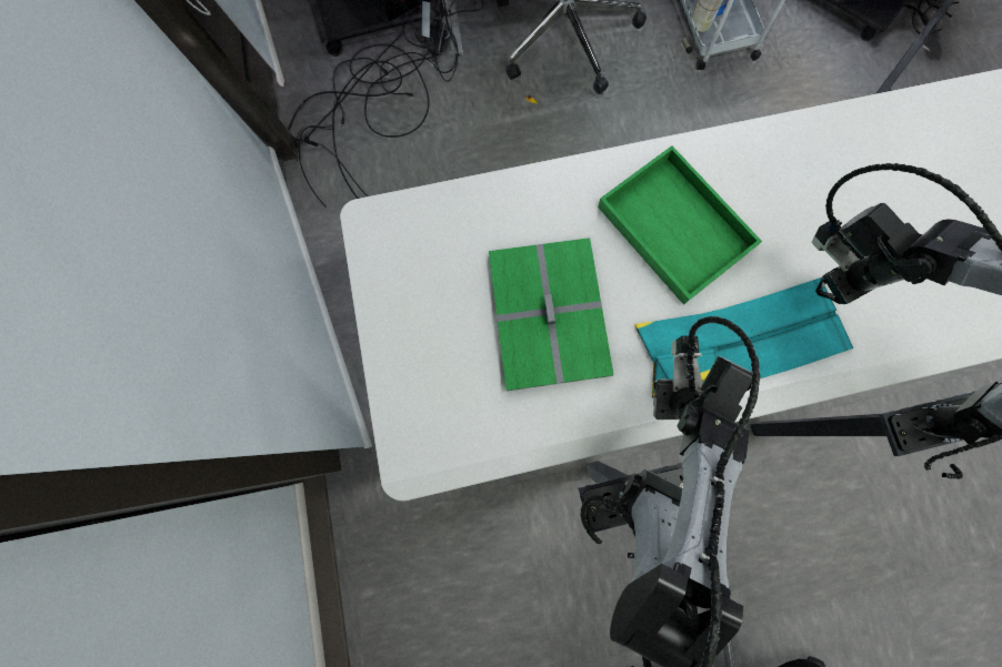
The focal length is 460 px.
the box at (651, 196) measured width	28.7 centimeters
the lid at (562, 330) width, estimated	21.6 centimeters
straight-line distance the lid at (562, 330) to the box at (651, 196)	36.5 centimeters
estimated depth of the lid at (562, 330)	93.2 centimeters
